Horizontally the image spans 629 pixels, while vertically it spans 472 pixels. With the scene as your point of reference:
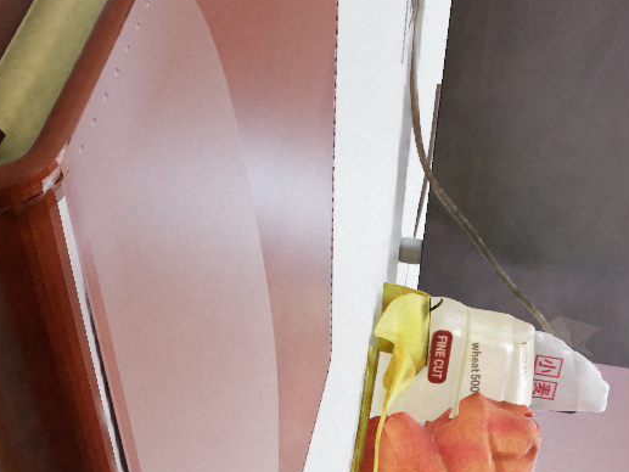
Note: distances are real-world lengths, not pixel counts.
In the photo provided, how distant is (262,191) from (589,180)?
81.6 centimetres

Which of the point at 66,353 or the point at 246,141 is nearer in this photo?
the point at 66,353

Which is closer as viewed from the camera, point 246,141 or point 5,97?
point 5,97

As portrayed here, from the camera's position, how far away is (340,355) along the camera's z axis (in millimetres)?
636

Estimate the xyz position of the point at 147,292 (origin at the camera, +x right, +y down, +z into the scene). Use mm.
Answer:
(-20, 7, 139)

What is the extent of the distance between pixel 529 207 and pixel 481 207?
0.135 ft

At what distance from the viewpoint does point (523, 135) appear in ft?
3.18

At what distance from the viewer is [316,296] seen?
30.1 cm

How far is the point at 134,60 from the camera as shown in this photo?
121 mm

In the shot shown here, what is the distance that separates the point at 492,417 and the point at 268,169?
0.72m

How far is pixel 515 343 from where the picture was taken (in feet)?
3.07

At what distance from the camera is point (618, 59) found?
90.8cm

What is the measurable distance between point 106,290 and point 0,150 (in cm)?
1.9

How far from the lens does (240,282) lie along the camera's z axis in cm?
19.7

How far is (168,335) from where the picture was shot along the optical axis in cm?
15.2

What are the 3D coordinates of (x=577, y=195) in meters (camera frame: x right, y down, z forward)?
(0.220, -0.033, 0.997)

